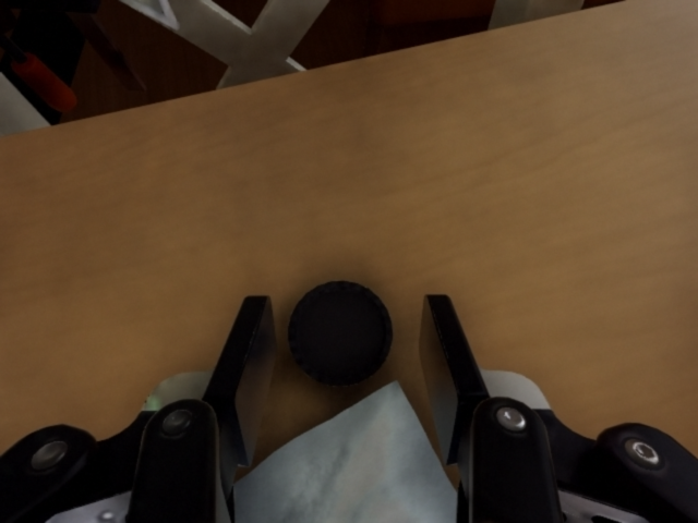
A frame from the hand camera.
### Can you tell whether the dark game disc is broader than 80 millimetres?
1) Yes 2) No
2)

